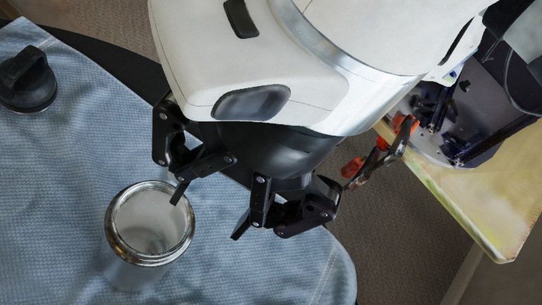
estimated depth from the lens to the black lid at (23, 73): 58.3cm
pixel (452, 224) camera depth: 179.6cm
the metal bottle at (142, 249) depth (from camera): 57.4cm
